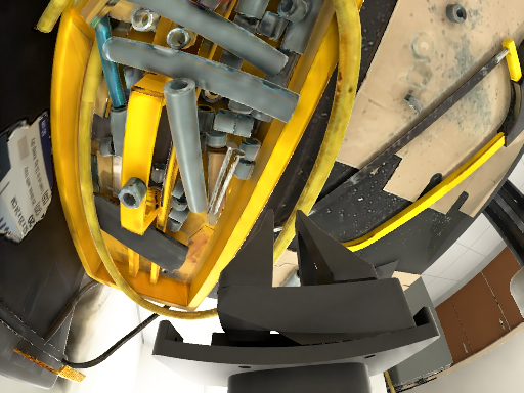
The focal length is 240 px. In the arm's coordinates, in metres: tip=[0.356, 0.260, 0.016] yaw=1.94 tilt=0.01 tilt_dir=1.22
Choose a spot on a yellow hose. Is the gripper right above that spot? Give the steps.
Yellow hose: pixel (351, 40)
Where the gripper would land: (276, 157)
Offset right in the picture ≈ 0.038 m
Offset up in the picture ≈ 0.112 m
Picture right, in the arm's axes = (cos(yaw), sin(yaw)) = (cos(1.94), sin(1.94)) = (-0.361, 0.933)
Picture up, in the arm's axes = (-sin(yaw), cos(yaw)) = (-0.933, -0.361)
Move = offset right · picture right + offset up · picture up = 0.038 · (-0.361, 0.933) + 0.112 · (-0.933, -0.361) = (-0.118, -0.005) m
New position = tip + move = (0.356, 0.260) + (-0.118, -0.005) = (0.238, 0.255) m
Length of the move = √((-0.118)² + (-0.005)²) = 0.118 m
Lined up (within 0.02 m)? 0.118 ≥ 0.02, so no
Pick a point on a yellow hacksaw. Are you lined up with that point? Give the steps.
Yellow hacksaw: pixel (513, 126)
Where the gripper would land: (276, 157)
Offset right in the picture ≈ 0.294 m
Offset up in the picture ≈ 0.076 m
Picture right, in the arm's axes = (cos(yaw), sin(yaw)) = (cos(1.94), sin(1.94)) = (-0.361, 0.933)
Picture up, in the arm's axes = (-sin(yaw), cos(yaw)) = (-0.933, -0.361)
Move = offset right · picture right + offset up · picture up = 0.294 · (-0.361, 0.933) + 0.076 · (-0.933, -0.361) = (-0.177, 0.247) m
New position = tip + move = (0.356, 0.260) + (-0.177, 0.247) = (0.179, 0.507) m
Length of the move = √((-0.177)² + 0.247²) = 0.304 m
Lined up (within 0.02 m)? 0.304 ≥ 0.02, so no
